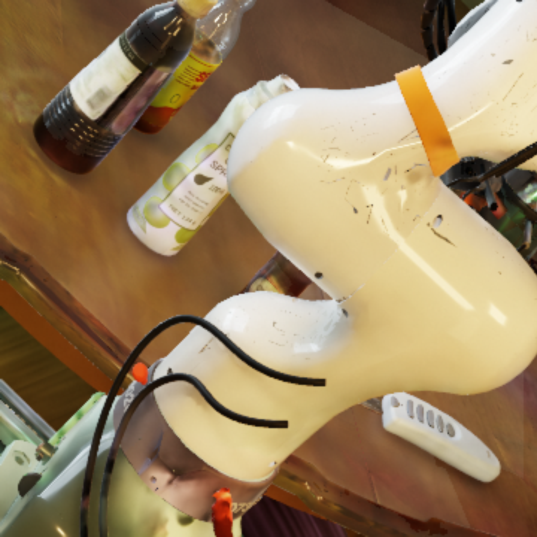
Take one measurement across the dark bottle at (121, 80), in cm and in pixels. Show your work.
Real size ≈ 18.5 cm
Edges: (50, 159), (184, 10)
Apparent size = √((184 - 50)² + (159 - 10)²) = 200 px
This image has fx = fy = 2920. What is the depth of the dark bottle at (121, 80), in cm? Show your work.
Depth = focal length · real size / apparent size = 2920 · 18.5 / 200 = 270.1 cm
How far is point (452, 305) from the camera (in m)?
1.96
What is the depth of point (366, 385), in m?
2.00
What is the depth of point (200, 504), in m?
2.04
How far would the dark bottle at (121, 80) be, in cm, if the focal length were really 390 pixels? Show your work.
Depth = focal length · real size / apparent size = 390 · 18.5 / 200 = 36.1 cm
